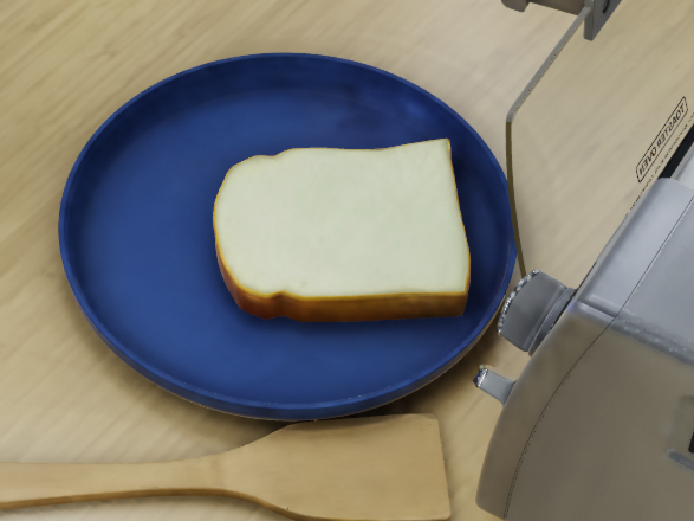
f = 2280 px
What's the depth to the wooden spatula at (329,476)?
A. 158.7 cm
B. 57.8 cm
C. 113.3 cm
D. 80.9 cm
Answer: C
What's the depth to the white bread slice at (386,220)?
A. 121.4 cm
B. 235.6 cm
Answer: A
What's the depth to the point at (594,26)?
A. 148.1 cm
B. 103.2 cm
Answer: B
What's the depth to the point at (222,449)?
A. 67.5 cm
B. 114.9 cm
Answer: B
